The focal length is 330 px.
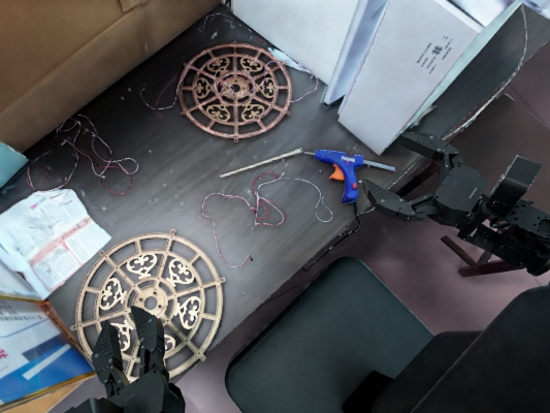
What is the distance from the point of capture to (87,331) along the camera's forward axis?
0.578 metres

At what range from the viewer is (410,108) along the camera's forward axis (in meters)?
0.585

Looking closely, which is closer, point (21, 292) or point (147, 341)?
point (147, 341)

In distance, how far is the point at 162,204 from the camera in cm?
66.4

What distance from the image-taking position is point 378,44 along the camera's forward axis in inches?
21.41

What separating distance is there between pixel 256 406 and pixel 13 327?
67.7cm

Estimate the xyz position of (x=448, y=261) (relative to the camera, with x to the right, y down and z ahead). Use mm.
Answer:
(752, 240, 1442)

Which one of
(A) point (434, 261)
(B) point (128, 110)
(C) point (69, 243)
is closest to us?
(C) point (69, 243)

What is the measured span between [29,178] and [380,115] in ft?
2.364

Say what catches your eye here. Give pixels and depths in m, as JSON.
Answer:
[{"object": "blue hot glue gun", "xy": [346, 165], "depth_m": 0.699}, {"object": "narrow white box", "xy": [400, 70], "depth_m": 0.545}, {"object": "bronze lattice disc", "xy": [164, 299], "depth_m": 0.599}, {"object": "reddish lattice disc", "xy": [241, 82], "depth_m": 0.766}, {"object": "paper sheet", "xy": [56, 217], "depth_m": 0.634}]

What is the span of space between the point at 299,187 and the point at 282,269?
0.180 metres

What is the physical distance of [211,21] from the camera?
2.710ft

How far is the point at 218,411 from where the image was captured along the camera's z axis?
1.191 m

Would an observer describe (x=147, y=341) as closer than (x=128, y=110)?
Yes

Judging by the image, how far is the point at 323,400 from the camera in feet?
3.086

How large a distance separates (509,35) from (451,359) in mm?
923

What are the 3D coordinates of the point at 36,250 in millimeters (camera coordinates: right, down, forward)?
(-455, 84, 609)

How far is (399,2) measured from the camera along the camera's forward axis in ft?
1.531
